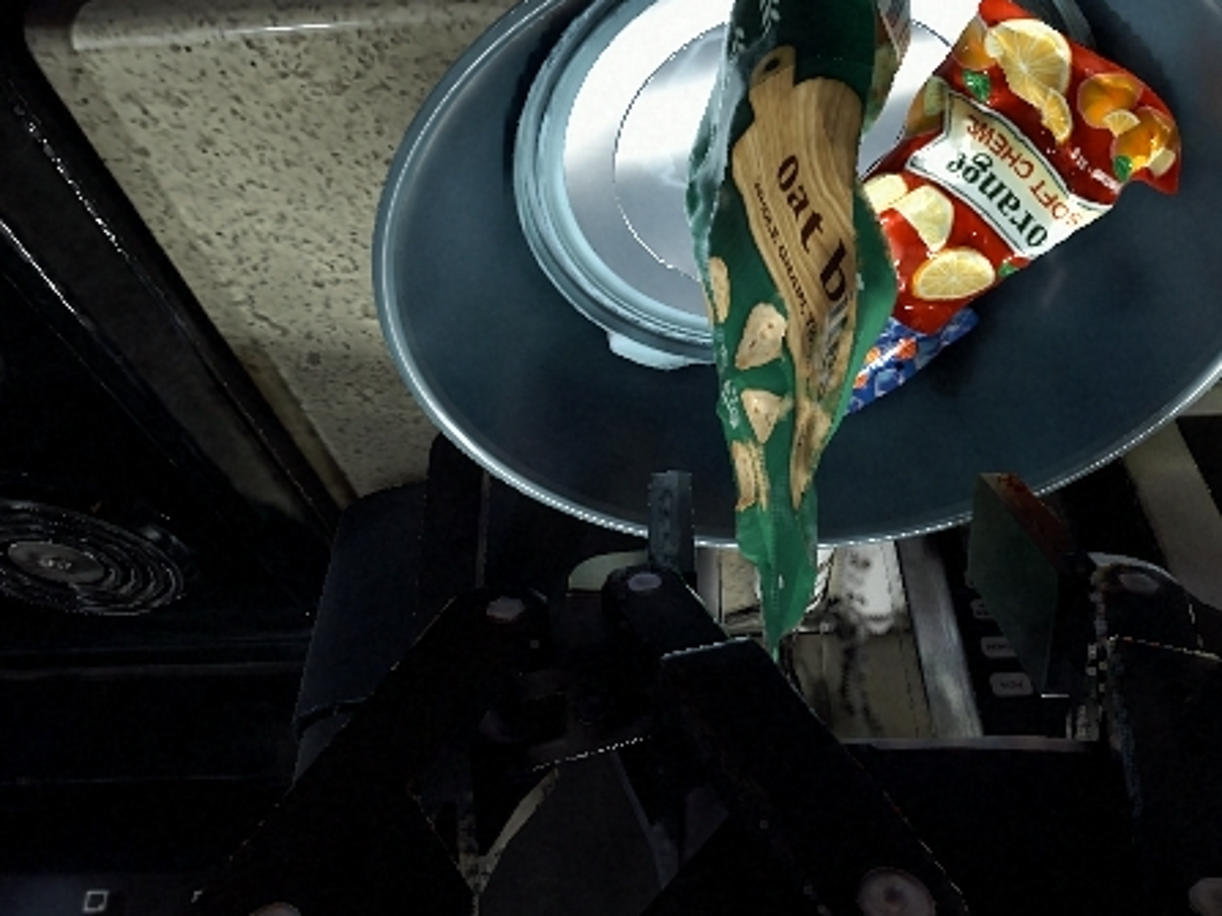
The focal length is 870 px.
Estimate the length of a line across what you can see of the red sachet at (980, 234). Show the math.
Actual size ≈ 13.2 cm
Endpoints: (914, 330), (1104, 59)
Apparent size = √((1104 - 914)² + (330 - 59)²) = 331 px
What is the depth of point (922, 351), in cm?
40.6
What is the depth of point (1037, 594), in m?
0.134
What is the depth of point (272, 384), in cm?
51.1
